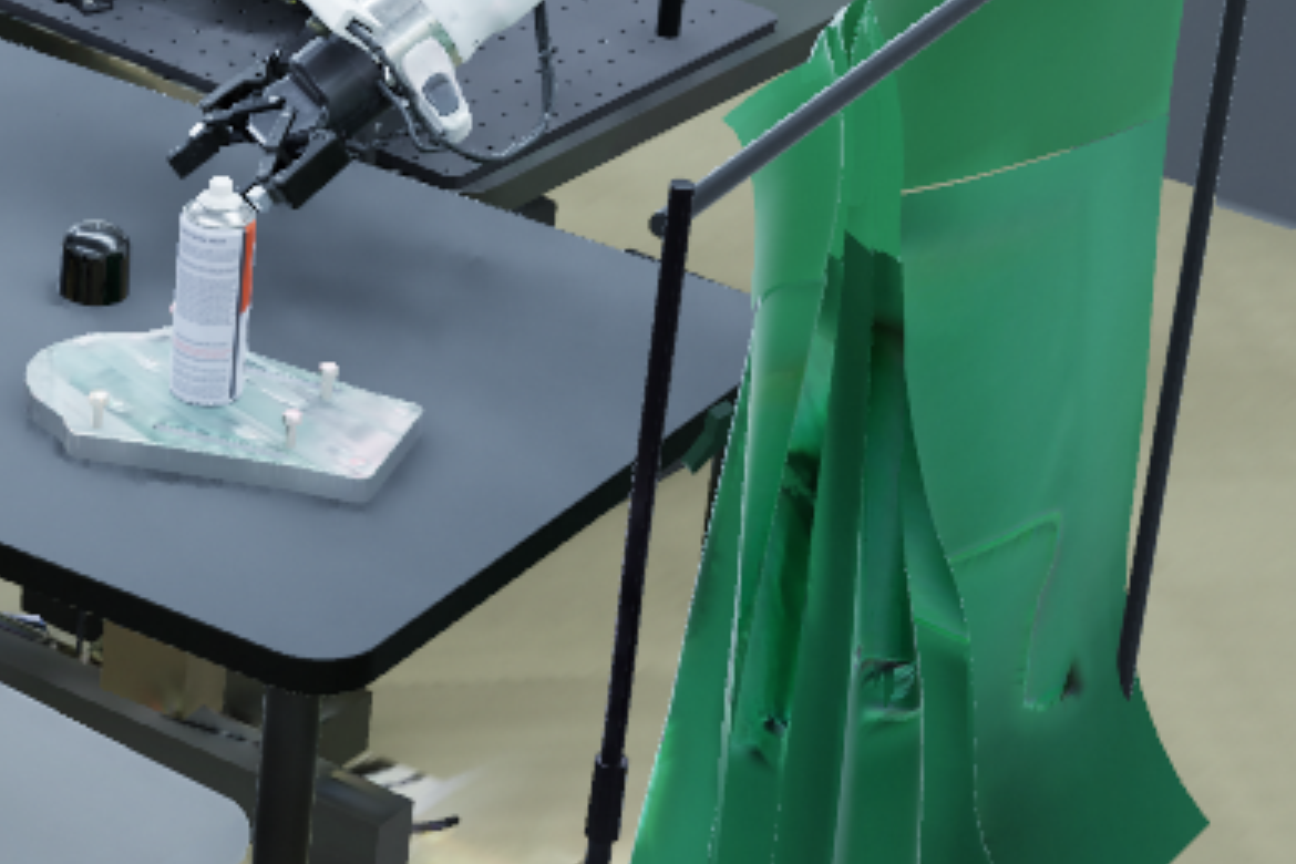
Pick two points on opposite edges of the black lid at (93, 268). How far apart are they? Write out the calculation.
True span ≈ 6.3 cm
Edge pixels: (93, 219), (93, 304)
Apparent span = 304 - 219 = 85 px
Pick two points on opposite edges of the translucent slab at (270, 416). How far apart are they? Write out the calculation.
True span ≈ 28.0 cm
Edge pixels: (26, 377), (414, 439)
Apparent span = √((414 - 26)² + (439 - 377)²) = 393 px
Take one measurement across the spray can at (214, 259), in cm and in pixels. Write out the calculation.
True span ≈ 17.1 cm
Edge pixels: (204, 408), (221, 176)
Apparent span = √((221 - 204)² + (408 - 176)²) = 233 px
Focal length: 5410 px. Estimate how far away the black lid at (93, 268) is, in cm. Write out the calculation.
Depth = focal length · true span / apparent span = 5410 · 6.3 / 85 = 401.0 cm
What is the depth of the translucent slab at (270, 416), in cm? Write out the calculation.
Depth = focal length · true span / apparent span = 5410 · 28.0 / 393 = 385.4 cm
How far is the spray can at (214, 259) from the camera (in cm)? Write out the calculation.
Depth = focal length · true span / apparent span = 5410 · 17.1 / 233 = 397.0 cm
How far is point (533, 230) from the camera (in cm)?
417.5
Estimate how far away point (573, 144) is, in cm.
435.0
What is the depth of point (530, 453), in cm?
384.6
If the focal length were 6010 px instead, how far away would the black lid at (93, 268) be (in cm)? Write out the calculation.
Depth = focal length · true span / apparent span = 6010 · 6.3 / 85 = 445.4 cm
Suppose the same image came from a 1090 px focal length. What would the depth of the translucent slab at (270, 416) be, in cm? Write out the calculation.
Depth = focal length · true span / apparent span = 1090 · 28.0 / 393 = 77.7 cm
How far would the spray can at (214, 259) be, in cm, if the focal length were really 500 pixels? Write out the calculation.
Depth = focal length · true span / apparent span = 500 · 17.1 / 233 = 36.7 cm
